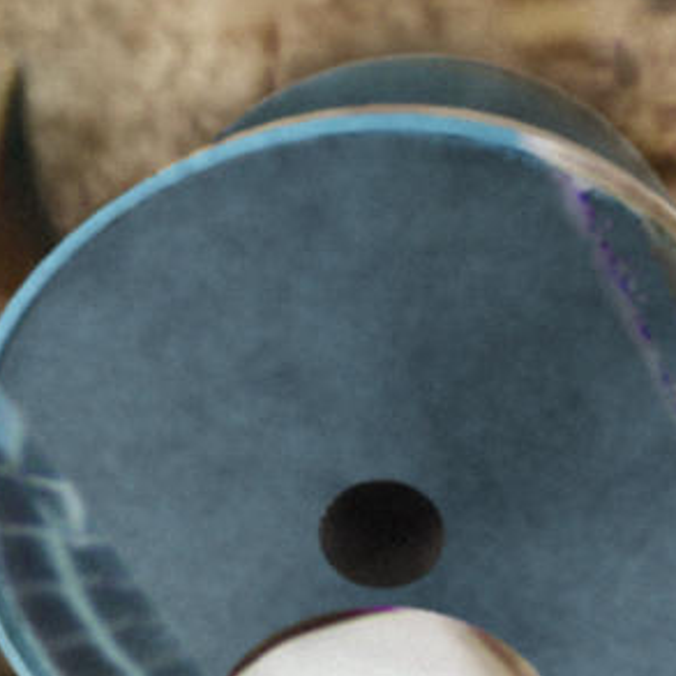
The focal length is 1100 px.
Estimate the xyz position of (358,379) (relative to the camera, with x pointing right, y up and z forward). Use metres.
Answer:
(0.003, -0.006, 0.161)

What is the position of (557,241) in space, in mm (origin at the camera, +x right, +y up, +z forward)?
(30, 13, 151)

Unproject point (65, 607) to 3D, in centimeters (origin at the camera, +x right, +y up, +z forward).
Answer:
(-4.4, -4.4, 18.0)

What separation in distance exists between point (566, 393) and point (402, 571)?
43 millimetres

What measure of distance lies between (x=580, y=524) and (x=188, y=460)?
0.061 meters

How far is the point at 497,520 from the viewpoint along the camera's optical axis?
16.8 cm

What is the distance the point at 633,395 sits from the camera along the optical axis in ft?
0.521

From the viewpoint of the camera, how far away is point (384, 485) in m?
0.208

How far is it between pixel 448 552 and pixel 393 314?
0.041m

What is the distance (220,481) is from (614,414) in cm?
6.1

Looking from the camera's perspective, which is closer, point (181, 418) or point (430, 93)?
point (181, 418)

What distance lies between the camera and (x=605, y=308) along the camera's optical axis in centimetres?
15.4

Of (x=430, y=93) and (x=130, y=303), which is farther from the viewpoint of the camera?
(x=430, y=93)

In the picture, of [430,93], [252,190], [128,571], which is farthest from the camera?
[430,93]

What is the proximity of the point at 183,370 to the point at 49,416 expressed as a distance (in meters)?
0.022

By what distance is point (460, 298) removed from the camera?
155mm

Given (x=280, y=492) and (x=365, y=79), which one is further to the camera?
(x=365, y=79)

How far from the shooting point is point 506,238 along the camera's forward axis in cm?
15.1

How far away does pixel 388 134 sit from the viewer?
0.147 metres

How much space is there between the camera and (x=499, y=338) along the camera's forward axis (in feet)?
0.515

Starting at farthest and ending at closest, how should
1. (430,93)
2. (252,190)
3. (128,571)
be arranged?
(430,93)
(128,571)
(252,190)

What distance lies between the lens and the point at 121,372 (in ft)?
0.537
